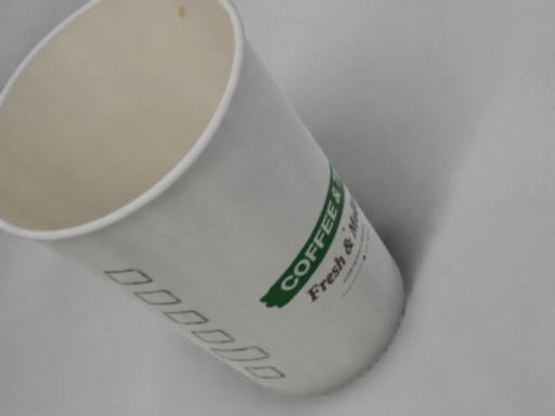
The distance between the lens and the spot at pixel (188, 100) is 543mm.
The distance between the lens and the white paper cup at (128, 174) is 548mm.
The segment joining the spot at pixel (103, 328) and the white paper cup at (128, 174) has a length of 88mm.
